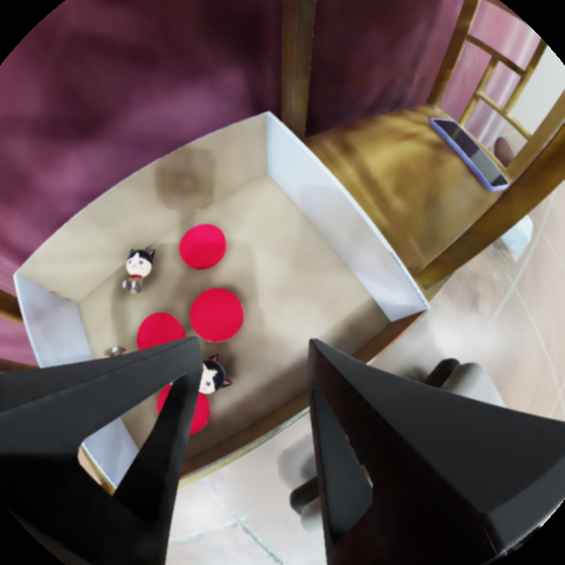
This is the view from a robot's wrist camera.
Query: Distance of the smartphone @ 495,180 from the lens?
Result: The depth is 27.6 centimetres.
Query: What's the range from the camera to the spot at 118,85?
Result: The spot at 118,85 sits about 13.3 centimetres away.
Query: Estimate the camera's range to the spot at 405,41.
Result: It's about 22.6 centimetres away.
